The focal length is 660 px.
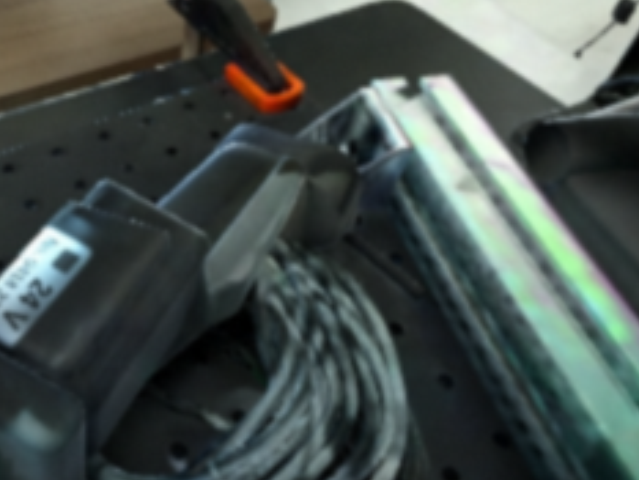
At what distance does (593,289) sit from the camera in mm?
261

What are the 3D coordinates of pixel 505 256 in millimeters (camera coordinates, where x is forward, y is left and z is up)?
(261, -60, -5)

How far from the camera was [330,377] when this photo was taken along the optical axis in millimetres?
219

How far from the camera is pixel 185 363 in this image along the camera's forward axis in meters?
0.24

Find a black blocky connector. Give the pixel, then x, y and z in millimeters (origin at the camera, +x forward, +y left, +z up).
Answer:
[201, 264], at (194, 36, -7)

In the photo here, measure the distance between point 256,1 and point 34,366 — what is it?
18.55 inches

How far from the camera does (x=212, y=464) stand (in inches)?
7.16

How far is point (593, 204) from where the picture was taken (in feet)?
0.91

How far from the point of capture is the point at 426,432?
25.3 centimetres

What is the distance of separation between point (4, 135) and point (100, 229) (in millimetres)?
172

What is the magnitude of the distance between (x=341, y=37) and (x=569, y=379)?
0.26m

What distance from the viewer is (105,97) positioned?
0.34 meters

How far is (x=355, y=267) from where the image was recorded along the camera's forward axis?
11.50 inches

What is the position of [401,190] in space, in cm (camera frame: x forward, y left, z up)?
(30.7, -3.1, 2.2)

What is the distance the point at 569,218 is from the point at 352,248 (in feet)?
0.26
